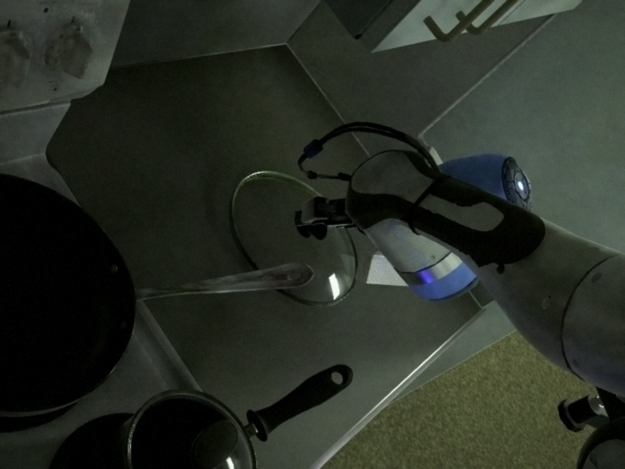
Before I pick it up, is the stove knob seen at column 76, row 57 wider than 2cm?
yep

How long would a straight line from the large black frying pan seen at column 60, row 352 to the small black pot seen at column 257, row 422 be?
22cm

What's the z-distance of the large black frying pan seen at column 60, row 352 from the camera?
81cm

